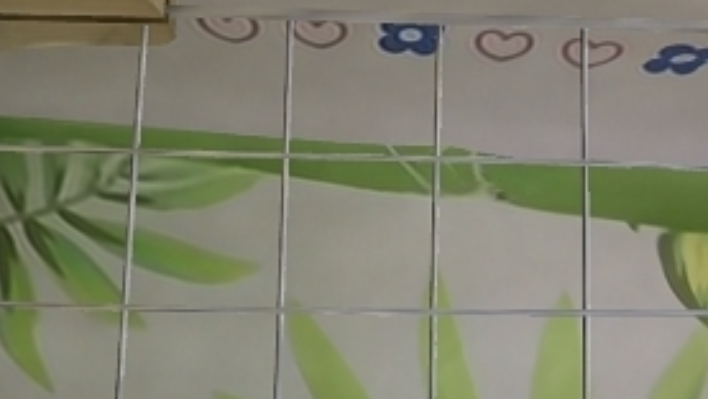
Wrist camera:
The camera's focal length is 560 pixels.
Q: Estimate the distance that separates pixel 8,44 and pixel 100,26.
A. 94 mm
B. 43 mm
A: B.
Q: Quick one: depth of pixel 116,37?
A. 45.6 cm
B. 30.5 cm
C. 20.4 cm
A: C.
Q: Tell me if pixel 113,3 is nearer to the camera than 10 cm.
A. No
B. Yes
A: A.
